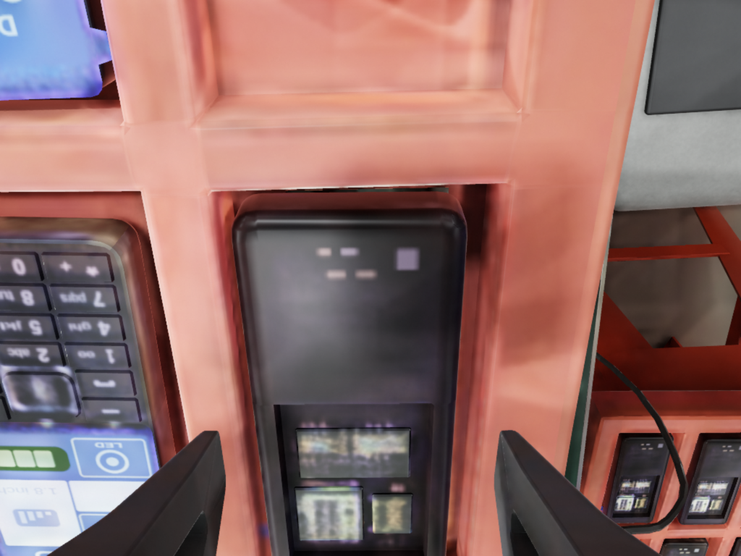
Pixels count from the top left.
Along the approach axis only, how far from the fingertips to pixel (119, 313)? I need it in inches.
0.8in
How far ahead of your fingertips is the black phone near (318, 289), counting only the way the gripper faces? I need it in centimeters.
2.2cm
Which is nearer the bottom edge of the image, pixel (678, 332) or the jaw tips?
The jaw tips
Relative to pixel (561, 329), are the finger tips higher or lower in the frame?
Lower
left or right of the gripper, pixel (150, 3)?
Left
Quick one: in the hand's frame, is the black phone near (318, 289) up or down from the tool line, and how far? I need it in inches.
0.9in up
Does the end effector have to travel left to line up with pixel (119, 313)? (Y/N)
Y
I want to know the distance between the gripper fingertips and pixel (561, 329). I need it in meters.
0.051m
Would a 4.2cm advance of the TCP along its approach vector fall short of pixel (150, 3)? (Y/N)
N
